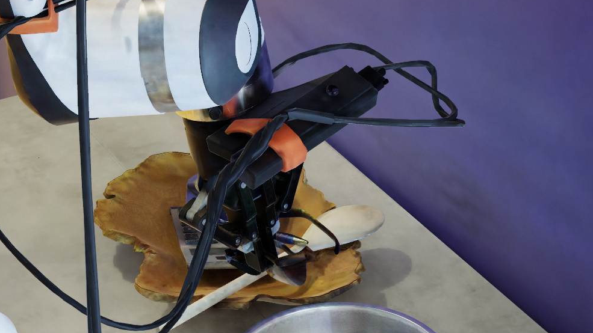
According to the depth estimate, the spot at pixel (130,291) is 176 cm from the camera.
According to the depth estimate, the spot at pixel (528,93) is 164 cm from the camera.
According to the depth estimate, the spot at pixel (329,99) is 142 cm from the camera.
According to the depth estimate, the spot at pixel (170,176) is 187 cm from the camera.
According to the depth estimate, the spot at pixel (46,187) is 193 cm from the camera.
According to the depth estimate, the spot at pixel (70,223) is 187 cm from the camera.
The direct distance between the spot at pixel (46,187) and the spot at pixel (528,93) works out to 57 cm.
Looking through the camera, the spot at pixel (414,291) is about 175 cm away.
